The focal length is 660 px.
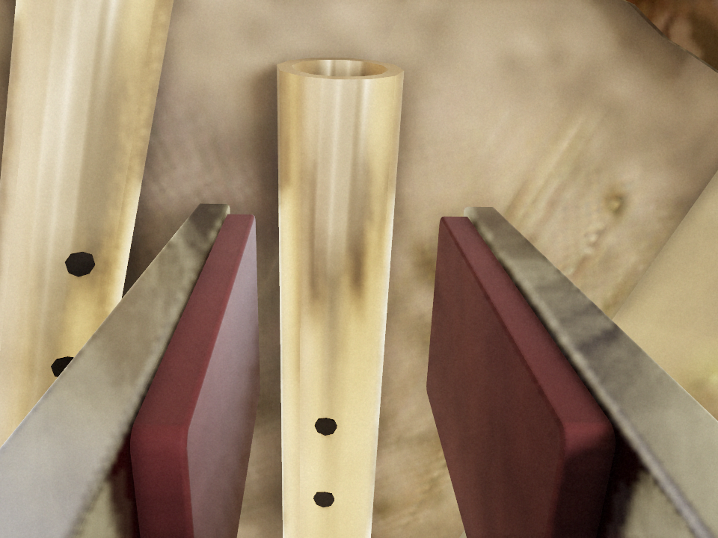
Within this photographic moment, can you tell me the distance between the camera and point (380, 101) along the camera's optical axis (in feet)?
0.244

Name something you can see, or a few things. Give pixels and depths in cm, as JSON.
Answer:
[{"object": "pale yellow-tan tube", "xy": [332, 261], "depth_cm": 8.1}]

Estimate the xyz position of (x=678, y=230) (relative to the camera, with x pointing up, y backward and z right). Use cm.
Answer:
(0.6, -11.2, 5.4)

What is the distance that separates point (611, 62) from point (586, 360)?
0.219ft

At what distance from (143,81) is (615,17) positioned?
6.5 cm

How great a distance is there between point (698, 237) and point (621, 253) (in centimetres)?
1.2

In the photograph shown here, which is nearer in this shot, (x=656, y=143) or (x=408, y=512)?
(x=656, y=143)

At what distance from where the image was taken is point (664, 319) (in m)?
0.109

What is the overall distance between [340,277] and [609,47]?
2.01 inches

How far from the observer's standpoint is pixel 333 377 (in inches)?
3.51

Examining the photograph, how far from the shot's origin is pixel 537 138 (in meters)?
0.098

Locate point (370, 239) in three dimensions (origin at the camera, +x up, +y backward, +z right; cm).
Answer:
(0.4, -8.2, 0.1)

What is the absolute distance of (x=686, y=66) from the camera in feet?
0.324

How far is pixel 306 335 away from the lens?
8.7cm

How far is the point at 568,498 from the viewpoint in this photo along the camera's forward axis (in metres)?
0.038

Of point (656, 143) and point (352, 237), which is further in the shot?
point (656, 143)

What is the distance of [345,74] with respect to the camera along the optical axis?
84 millimetres

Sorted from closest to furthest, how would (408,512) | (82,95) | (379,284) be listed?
(82,95), (379,284), (408,512)
